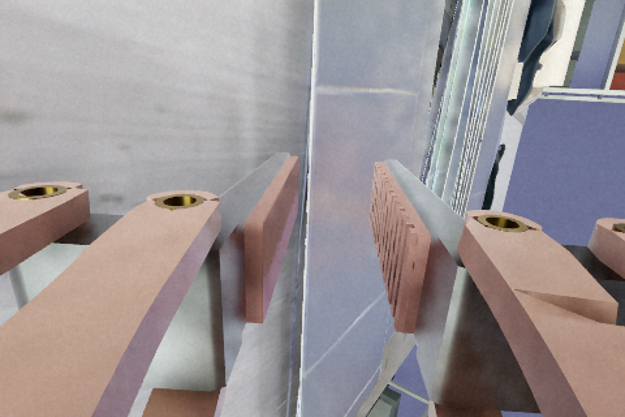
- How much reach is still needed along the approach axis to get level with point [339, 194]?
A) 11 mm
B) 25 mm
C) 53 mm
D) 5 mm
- B
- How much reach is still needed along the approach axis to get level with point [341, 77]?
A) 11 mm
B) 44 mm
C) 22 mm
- C
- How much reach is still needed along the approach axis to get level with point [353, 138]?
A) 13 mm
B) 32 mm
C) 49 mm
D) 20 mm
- B
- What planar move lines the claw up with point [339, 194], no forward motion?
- 1 mm to the right; 9 mm down.
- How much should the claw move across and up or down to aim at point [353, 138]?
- 7 mm to the right; 11 mm up.
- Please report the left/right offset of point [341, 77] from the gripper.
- 2 mm to the right.
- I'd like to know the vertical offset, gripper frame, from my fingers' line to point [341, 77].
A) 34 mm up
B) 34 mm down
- A
